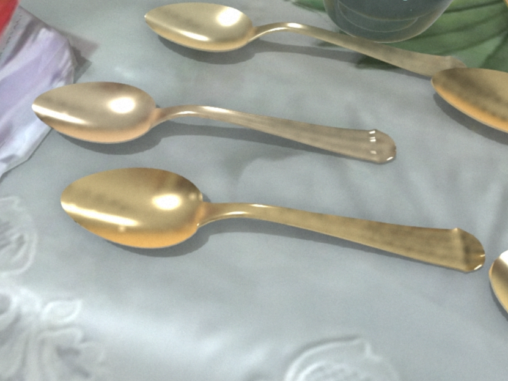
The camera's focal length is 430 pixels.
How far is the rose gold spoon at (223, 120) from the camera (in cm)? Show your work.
Actual size ≈ 15.3 cm
Endpoints: (32, 107), (381, 131)
Size in the image = √((381 − 32)² + (131 − 107)²) = 350 px
Distance from the camera = focal length × actual size / size in the image = 430 × 15.3 / 350 = 18.8 cm
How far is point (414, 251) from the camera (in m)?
0.15
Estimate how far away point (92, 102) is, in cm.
19.9
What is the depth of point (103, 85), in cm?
19.8
